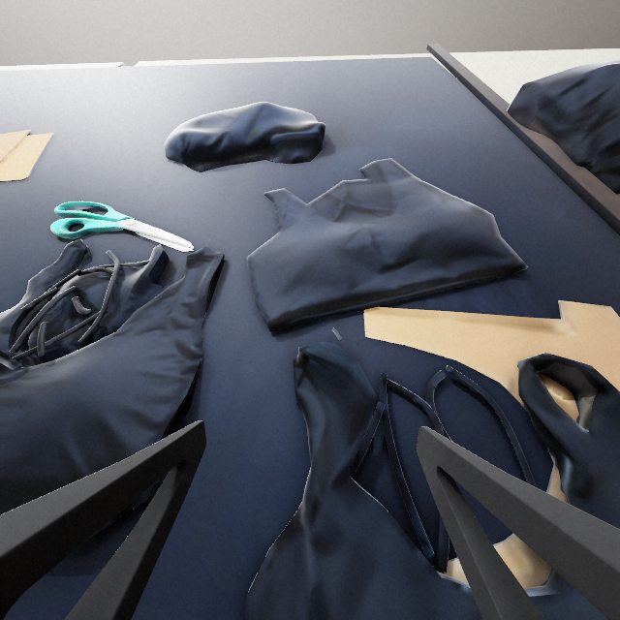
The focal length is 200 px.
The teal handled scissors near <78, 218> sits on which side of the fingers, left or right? Left
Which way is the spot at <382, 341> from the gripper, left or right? Right
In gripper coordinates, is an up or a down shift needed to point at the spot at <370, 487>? Down
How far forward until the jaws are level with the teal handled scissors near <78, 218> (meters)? 0.234 m
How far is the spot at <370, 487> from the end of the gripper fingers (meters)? 0.111 m
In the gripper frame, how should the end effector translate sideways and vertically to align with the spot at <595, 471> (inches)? Right 8.0 in, down 2.6 in
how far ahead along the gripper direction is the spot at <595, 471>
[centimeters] 4.1 cm
